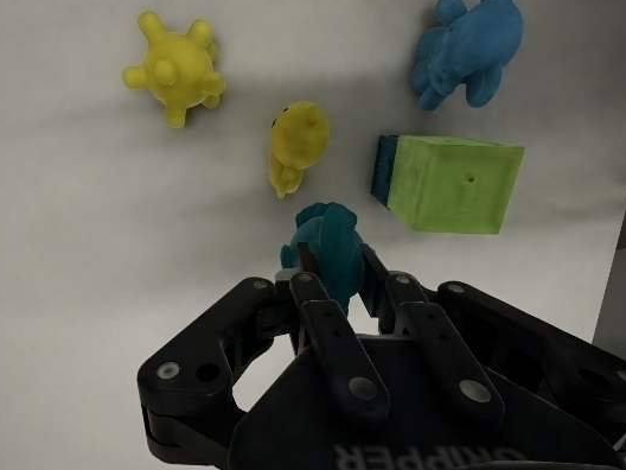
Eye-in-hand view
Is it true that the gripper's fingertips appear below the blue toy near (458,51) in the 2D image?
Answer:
yes
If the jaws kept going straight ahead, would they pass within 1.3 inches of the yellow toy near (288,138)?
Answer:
no
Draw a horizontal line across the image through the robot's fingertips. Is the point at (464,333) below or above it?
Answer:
below
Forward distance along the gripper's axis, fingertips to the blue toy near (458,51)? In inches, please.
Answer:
2.4 inches
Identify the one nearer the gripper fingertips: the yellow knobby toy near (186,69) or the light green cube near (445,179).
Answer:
the light green cube
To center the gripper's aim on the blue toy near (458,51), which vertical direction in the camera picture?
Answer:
up
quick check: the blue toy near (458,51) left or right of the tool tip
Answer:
right
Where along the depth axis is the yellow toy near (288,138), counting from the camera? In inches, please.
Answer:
8.2 inches
